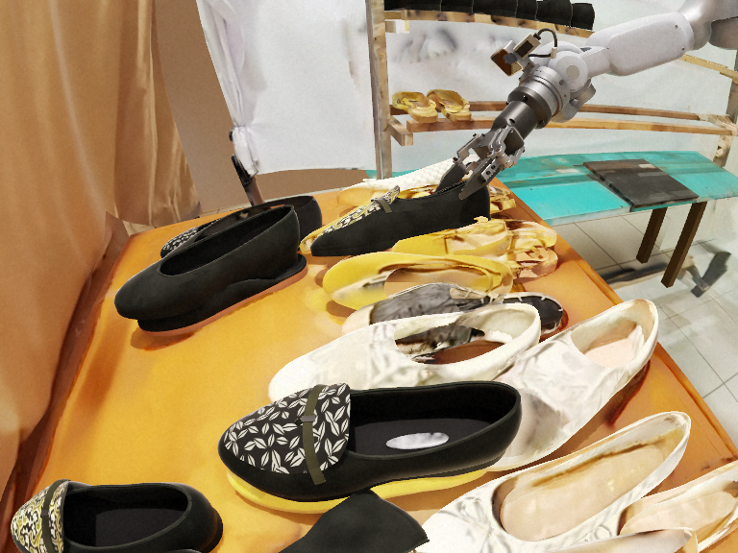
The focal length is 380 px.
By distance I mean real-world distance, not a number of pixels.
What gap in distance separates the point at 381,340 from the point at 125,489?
0.846ft

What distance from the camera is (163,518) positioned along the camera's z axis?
0.791 feet

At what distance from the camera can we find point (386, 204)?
1.419 feet

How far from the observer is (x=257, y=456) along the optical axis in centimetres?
23.9

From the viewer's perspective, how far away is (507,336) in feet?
1.22

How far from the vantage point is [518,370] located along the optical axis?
0.30m

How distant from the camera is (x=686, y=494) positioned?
212mm

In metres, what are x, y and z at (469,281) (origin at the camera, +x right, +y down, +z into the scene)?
(0.115, 0.006, 0.428)

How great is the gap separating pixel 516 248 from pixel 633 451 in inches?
11.88

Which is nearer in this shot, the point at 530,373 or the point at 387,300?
the point at 530,373

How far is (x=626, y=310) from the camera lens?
1.135 ft

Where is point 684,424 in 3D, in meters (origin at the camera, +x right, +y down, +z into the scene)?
(0.262, 0.123, 0.226)

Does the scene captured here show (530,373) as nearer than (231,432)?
No

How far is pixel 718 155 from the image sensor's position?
114.4 centimetres

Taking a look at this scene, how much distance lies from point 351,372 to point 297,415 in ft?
0.24

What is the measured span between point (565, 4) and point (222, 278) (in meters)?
0.90

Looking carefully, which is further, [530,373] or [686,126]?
[686,126]
